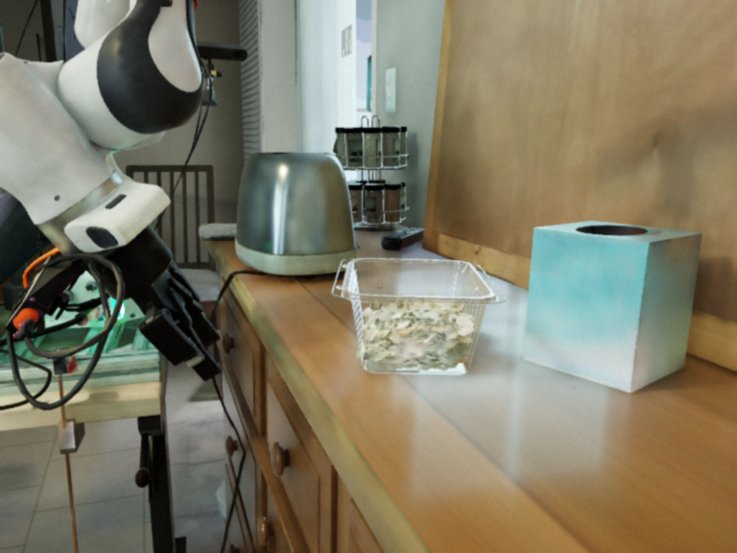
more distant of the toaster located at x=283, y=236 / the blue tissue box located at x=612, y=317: The toaster
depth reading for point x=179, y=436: 235.4 centimeters
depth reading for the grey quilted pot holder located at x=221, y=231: 136.7 centimeters
